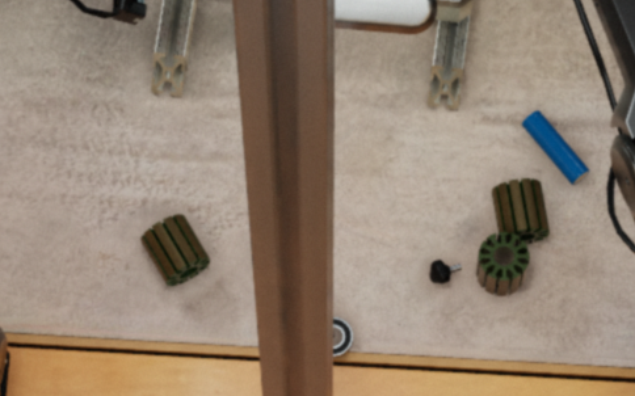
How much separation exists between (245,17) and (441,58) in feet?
3.926

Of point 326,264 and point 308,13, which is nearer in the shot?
point 308,13

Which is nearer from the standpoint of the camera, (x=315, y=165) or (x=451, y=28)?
(x=315, y=165)

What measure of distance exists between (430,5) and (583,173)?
1.011 metres

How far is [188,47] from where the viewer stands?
2.492 m

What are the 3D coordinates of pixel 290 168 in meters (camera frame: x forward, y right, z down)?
(1.492, -0.013, -0.014)

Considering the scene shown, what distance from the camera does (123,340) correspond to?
7.970 ft

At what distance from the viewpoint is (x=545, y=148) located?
2.459 m

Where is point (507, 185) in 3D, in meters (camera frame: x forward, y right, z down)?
(2.426, 0.150, -0.010)

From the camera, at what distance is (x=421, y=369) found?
7.956 ft

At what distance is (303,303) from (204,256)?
0.754m

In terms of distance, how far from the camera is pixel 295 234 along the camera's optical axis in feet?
5.207

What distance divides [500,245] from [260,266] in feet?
2.678

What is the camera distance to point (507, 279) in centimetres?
239.4

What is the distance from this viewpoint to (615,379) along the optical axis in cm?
242.2

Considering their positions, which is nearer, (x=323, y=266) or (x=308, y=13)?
(x=308, y=13)

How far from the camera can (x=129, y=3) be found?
223.8 cm
